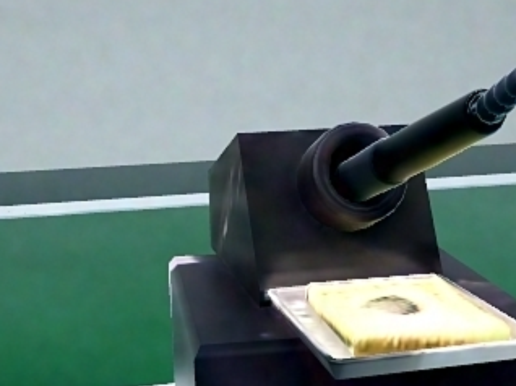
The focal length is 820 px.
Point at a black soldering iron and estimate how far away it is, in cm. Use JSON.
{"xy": [396, 166], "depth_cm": 25.6}
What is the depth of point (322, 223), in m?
0.308
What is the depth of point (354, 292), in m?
0.286
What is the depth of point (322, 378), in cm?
27.3
